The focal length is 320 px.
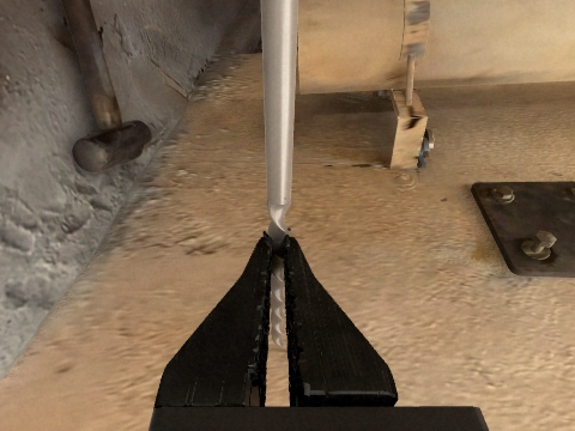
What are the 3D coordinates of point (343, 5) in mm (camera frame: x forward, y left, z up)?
(321, -55, 210)

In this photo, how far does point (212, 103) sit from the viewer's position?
53.4 cm

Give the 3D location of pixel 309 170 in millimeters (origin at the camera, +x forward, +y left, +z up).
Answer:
(395, -27, 55)

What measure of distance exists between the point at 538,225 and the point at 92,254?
435 mm

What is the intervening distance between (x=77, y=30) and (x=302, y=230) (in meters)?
0.293

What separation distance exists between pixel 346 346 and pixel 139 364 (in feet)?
0.731

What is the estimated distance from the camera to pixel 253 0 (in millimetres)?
1027

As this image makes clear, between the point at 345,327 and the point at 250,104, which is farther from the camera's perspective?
the point at 250,104

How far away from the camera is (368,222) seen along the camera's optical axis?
329 mm

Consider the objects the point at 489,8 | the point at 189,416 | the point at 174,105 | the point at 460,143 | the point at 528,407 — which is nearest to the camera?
the point at 189,416

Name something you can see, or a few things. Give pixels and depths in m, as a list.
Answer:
- beige pipe bracket [404, 147]: 0.364 m
- wooden handled hammer [107, 149]: 0.321 m
- protruding hex bolt [545, 243]: 0.267 m

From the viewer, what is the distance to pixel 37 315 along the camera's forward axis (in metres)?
0.267

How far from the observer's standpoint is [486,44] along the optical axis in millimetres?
321

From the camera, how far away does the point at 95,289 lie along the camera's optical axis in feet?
0.954

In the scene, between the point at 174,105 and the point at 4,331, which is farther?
the point at 174,105

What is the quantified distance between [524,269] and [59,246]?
0.409m

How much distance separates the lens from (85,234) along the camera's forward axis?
31.7cm

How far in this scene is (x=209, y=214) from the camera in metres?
0.353
